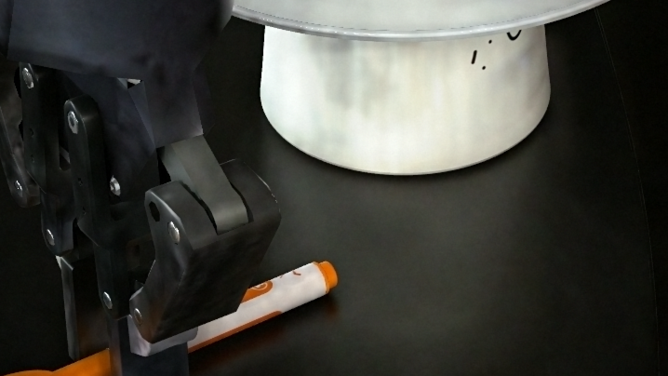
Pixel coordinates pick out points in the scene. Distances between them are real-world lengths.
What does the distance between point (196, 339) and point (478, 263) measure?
9.4 cm

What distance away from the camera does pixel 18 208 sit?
852mm

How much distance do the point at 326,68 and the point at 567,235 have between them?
91 millimetres

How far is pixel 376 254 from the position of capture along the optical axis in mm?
830

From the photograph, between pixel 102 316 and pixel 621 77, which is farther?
pixel 621 77

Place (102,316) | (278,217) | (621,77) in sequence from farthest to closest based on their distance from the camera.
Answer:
1. (621,77)
2. (102,316)
3. (278,217)

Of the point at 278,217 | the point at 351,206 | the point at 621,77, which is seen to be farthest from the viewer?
the point at 621,77

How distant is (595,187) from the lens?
0.85 metres

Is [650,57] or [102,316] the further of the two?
[650,57]

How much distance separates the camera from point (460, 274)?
2.694ft

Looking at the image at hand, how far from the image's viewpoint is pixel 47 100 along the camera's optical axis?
2.386ft

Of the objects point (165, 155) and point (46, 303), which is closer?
point (165, 155)

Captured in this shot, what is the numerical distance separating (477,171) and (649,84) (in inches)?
51.26

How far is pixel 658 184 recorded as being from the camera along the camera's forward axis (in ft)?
6.69

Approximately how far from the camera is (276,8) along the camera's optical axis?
78.8 centimetres

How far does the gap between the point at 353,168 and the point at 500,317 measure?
0.09 metres

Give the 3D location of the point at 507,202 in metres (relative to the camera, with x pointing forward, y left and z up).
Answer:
(0.850, -0.054, -0.004)

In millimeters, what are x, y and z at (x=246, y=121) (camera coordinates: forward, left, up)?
(888, 29, 22)

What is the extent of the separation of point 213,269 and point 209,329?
9.5 centimetres

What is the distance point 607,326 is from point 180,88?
17.3 cm

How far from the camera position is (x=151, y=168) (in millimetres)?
702

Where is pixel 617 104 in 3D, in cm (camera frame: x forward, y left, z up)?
(89.2, -9.2, 2.7)

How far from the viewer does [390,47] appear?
0.84m
